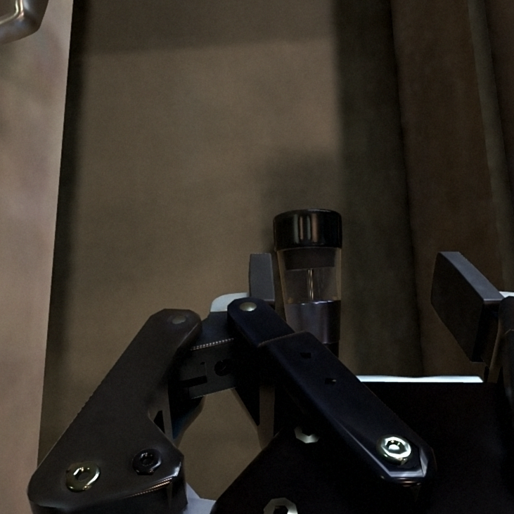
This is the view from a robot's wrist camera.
[request] Teleop check — nudging the hand 20 centimeters forward, would it still be short of the point at x=353, y=136? Return a boolean.
[reply] true
[request] Where does the point at x=181, y=233 sit laterally compared with the fingertips? (Unit: cm)
[reply] Best guess: 11.2 centimeters left.
[request] Relative to the TCP, is the point at x=353, y=136 off to the right? Return a boolean.
[reply] true
[request] I'm trying to aim at the point at x=78, y=65 — tell me the sideways and up/down shift. (Unit: cm)
[reply] Shift 23.4 centimeters left and 7.3 centimeters up.
